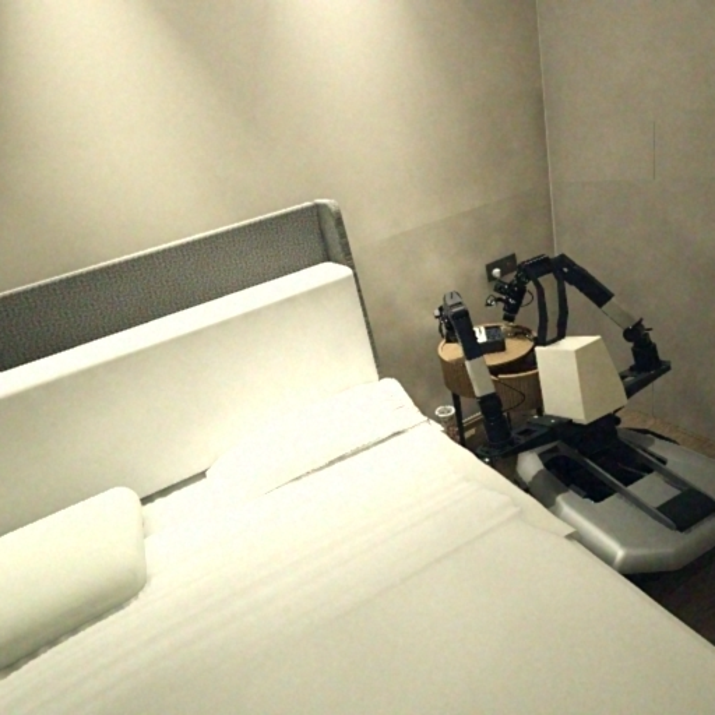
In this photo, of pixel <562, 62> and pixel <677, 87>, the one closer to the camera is pixel <677, 87>.
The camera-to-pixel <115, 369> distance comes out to 150 cm.
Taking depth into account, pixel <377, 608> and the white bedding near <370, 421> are 68 cm apart.
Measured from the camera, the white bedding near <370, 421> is 166 cm away.
